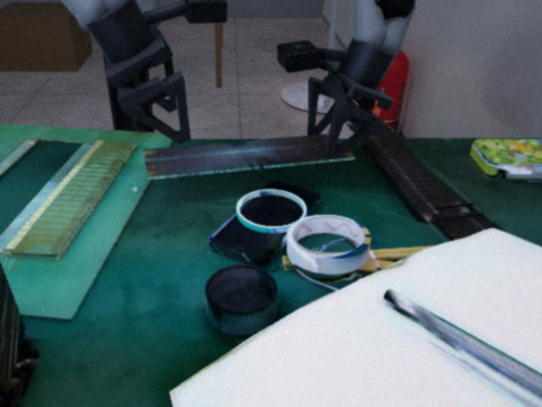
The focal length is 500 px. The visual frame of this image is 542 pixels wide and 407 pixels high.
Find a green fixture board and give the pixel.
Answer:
[71, 218]

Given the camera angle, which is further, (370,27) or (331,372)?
(370,27)

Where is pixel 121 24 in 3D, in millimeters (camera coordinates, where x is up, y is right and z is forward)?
(175, -146, 483)

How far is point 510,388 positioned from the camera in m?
0.325

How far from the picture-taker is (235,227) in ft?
1.843

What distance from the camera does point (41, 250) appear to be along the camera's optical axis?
52.1 cm

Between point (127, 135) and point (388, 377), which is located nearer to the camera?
point (388, 377)

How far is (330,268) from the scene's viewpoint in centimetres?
50.0

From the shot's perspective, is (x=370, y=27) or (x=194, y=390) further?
(x=370, y=27)

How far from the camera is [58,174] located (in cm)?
66.3

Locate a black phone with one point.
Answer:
(221, 237)

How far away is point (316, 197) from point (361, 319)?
0.882ft

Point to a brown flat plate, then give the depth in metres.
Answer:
(255, 156), 0.642 metres

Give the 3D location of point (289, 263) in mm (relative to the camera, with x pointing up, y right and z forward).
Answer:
(-63, 19, 523)

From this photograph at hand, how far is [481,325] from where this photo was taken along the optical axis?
0.367 m

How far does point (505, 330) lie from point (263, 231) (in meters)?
0.267

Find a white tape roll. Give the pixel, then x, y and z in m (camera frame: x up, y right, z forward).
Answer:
[358,230], at (-0.029, 0.095, 0.548)

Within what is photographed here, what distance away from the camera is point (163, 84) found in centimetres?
49.4

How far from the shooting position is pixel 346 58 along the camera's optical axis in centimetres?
60.6

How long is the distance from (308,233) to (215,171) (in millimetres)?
138

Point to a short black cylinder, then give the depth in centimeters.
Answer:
[251, 306], 46.4 centimeters

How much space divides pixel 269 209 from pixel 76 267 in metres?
0.224
